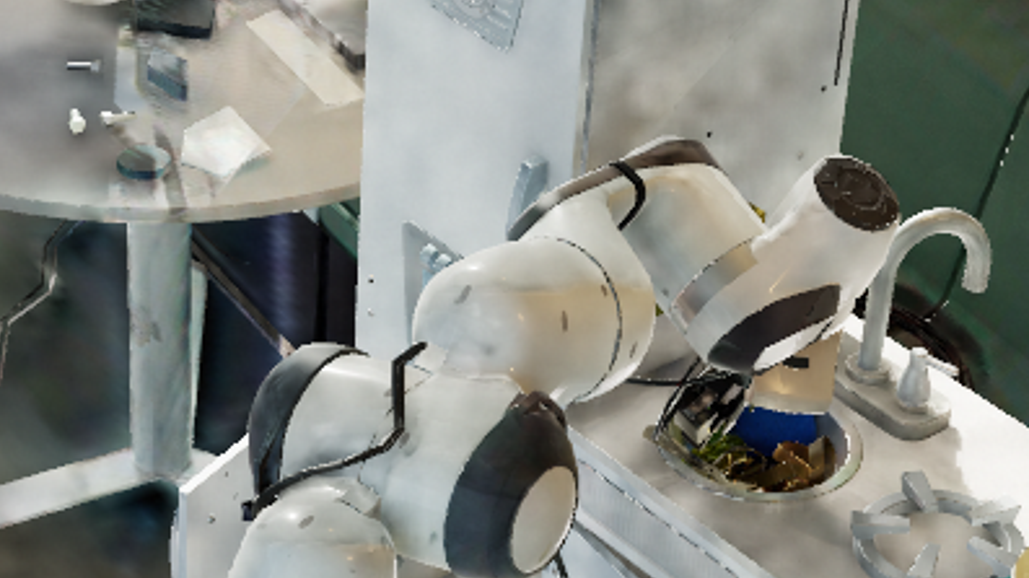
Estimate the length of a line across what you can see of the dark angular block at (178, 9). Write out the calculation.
Real size ≈ 10.8 cm
Opposite edges: (132, 2), (217, 15)
Apparent size = √((217 − 132)² + (15 − 2)²) = 86 px
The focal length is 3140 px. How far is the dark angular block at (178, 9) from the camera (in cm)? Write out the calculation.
Distance = focal length × real size ÷ apparent size = 3140 × 10.8 ÷ 86 = 394.3 cm
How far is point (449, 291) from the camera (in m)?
1.945
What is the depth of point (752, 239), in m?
2.229
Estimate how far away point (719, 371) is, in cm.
236.2
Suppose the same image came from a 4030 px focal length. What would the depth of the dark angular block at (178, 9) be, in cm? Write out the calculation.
Distance = focal length × real size ÷ apparent size = 4030 × 10.8 ÷ 86 = 506.1 cm
